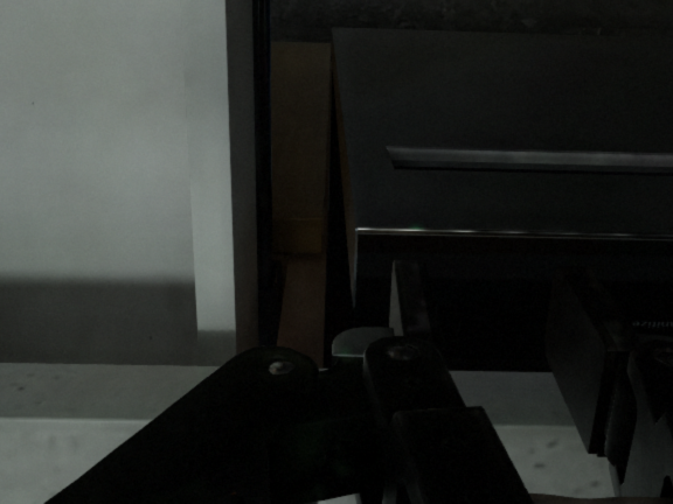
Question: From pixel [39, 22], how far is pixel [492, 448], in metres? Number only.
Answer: 0.287

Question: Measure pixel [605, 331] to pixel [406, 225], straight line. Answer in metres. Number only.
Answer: 0.121

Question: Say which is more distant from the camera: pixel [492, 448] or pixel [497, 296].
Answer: pixel [497, 296]

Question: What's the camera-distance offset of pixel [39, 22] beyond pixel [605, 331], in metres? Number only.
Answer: 0.184

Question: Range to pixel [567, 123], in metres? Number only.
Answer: 0.420

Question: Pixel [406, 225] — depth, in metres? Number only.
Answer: 0.254

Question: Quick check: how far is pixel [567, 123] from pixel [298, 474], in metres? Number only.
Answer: 0.342

